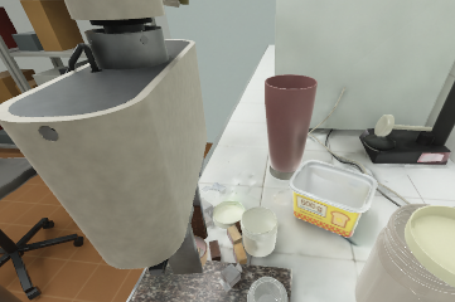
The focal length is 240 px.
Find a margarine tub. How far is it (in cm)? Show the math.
Location: (337, 210)
Edge pixels: (290, 179), (366, 210)
Size in pixels = √((366 - 290)² + (210 - 179)²) = 82 px
Physical size ≈ 12.2 cm
Depth = focal length · physical size / size in pixels = 240 · 12.2 / 82 = 35.7 cm
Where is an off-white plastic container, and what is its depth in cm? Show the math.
Location: (260, 224)
Edge pixels: (258, 206), (258, 256)
Size in pixels = 256 - 206 = 50 px
Physical size ≈ 7.5 cm
Depth = focal length · physical size / size in pixels = 240 · 7.5 / 50 = 36.0 cm
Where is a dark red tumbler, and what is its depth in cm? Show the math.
Location: (285, 144)
Edge pixels: (267, 127), (309, 127)
Size in pixels = 309 - 267 = 42 px
Physical size ≈ 8.1 cm
Depth = focal length · physical size / size in pixels = 240 · 8.1 / 42 = 46.3 cm
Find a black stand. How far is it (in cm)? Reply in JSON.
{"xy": [385, 141], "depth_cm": 57.1}
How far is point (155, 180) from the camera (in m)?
0.099
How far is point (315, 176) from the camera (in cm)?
44.8
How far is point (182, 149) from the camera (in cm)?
13.3
